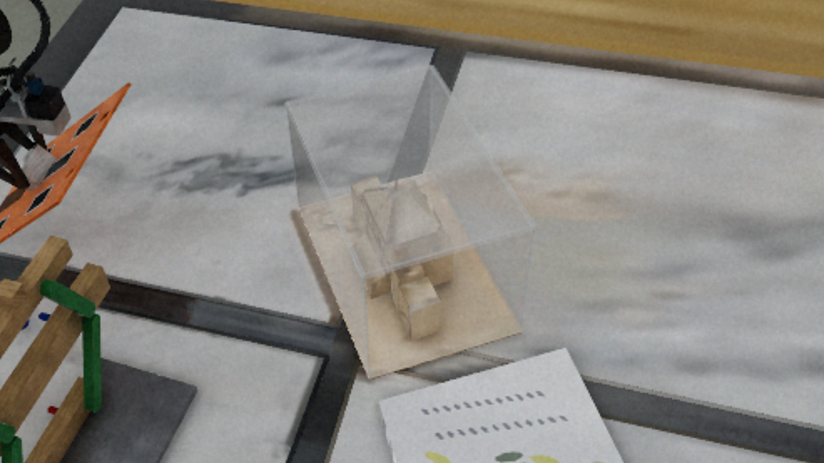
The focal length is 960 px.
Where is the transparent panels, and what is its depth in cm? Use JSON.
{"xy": [433, 194], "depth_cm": 101.0}
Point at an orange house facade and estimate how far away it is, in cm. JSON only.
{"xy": [67, 152], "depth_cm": 110.7}
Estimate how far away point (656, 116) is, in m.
1.336
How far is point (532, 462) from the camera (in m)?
0.971
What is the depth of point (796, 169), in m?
1.252
